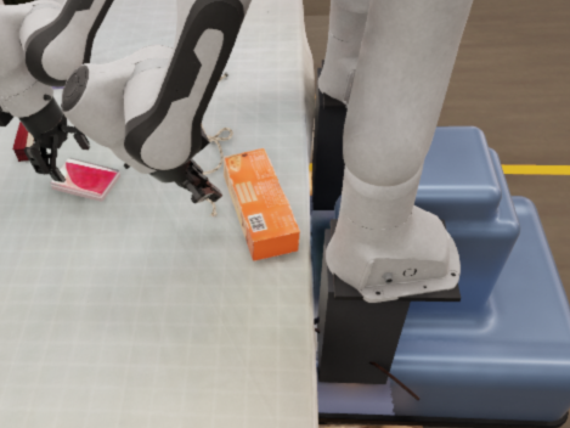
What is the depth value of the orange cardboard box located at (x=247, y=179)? 1.136 m
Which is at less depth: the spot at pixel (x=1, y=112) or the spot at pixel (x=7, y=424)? The spot at pixel (x=7, y=424)
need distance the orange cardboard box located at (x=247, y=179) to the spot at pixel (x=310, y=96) 0.392 m
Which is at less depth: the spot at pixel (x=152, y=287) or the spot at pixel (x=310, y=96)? The spot at pixel (x=152, y=287)
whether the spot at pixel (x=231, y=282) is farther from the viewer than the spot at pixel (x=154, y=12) No
